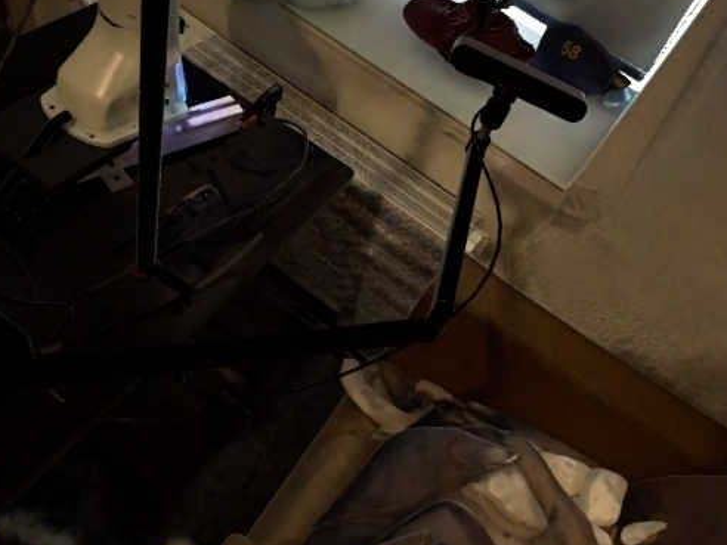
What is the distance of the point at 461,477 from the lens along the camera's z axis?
1039 mm

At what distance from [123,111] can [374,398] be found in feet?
2.158

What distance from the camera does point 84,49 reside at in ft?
3.032

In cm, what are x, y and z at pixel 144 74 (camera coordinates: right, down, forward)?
(-20.9, -18.9, 62.3)

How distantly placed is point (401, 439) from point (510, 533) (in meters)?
0.231

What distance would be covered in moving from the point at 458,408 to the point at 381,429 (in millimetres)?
150

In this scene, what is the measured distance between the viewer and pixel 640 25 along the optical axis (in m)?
1.338

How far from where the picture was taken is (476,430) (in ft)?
3.671

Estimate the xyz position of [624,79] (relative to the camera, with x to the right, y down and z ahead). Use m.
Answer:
(0.554, -0.411, 1.392)

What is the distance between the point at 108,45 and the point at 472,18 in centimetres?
72.7

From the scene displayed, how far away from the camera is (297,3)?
1.332 metres

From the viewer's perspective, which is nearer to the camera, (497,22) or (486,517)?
(486,517)

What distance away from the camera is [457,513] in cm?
100.1

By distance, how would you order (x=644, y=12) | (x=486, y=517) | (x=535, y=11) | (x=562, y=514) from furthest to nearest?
(x=535, y=11), (x=644, y=12), (x=486, y=517), (x=562, y=514)

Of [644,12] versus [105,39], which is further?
[644,12]

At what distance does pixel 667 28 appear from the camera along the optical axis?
130.2 centimetres

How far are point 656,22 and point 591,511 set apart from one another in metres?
0.949

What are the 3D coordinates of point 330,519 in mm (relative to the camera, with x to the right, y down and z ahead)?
(-54, 403, 1063)

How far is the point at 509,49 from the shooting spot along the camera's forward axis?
1334 millimetres

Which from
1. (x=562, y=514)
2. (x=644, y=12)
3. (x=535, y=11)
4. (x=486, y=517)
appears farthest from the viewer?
(x=535, y=11)

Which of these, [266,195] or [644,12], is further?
[644,12]

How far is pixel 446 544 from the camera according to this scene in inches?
37.39

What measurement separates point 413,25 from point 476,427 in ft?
2.592
